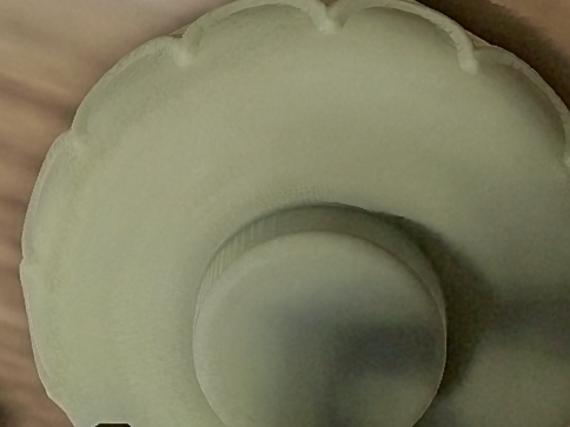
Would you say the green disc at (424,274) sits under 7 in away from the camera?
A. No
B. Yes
B.
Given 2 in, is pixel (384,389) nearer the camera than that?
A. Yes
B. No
B.
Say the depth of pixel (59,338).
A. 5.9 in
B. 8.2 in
A.
